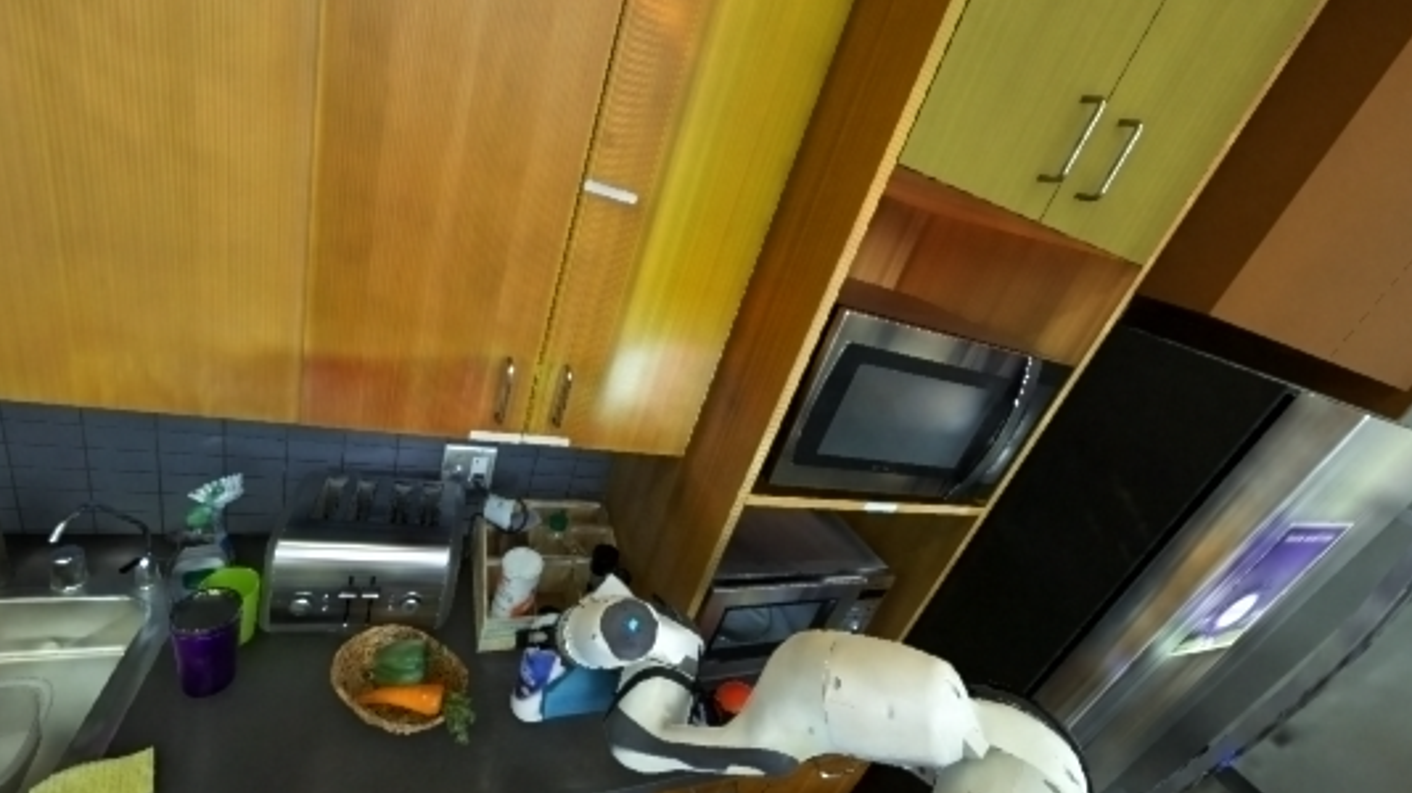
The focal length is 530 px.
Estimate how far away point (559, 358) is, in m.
0.817
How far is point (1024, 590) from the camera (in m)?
1.004
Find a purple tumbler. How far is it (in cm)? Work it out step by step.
Location: (215, 619)
Edge pixels: (206, 586), (206, 697)
Apparent size = 697 − 586 = 111 px
Real size ≈ 16.9 cm
Distance = focal length × real size / apparent size = 530 × 16.9 / 111 = 80.7 cm
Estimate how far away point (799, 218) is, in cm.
76.2
